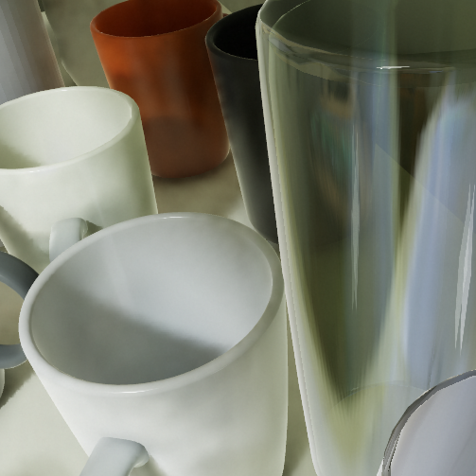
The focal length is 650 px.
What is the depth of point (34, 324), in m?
0.195
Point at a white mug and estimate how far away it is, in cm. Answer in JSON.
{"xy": [167, 369], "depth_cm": 26.5}
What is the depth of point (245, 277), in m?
0.229
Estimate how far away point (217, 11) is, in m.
0.386
